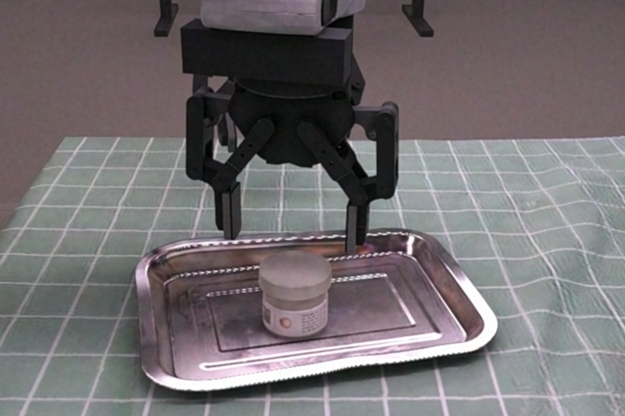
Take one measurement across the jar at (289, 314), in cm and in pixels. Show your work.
True span ≈ 4.7 cm
Edges: (263, 315), (327, 314)
Span in the image = √((327 − 263)² + (315 − 314)²) = 64 px
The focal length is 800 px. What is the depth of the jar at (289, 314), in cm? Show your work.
Depth = focal length × true span ÷ span in the image = 800 × 4.7 ÷ 64 = 58.8 cm
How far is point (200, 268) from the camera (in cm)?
66.7
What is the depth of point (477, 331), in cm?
58.6
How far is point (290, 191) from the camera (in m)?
0.820
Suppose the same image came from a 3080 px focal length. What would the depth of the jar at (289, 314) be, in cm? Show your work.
Depth = focal length × true span ÷ span in the image = 3080 × 4.7 ÷ 64 = 226.2 cm
